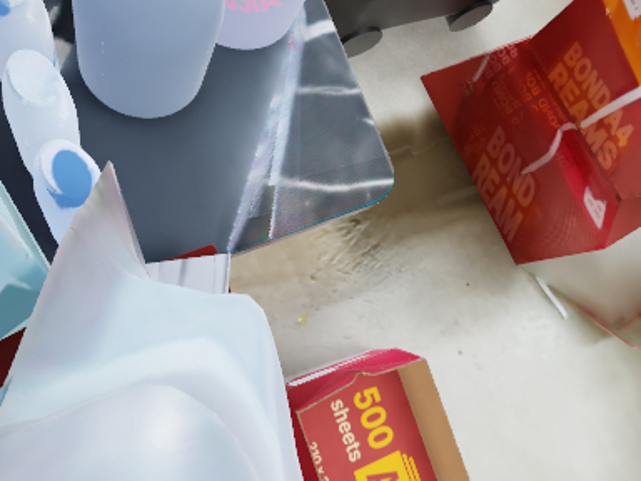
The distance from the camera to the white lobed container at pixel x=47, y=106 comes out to 24 cm.
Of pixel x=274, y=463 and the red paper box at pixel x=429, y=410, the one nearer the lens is pixel x=274, y=463.
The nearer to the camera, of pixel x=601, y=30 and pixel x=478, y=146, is pixel x=601, y=30.
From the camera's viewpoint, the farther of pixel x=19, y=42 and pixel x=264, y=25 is pixel x=264, y=25.
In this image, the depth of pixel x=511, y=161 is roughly 118 cm.
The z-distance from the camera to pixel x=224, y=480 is 13 cm.
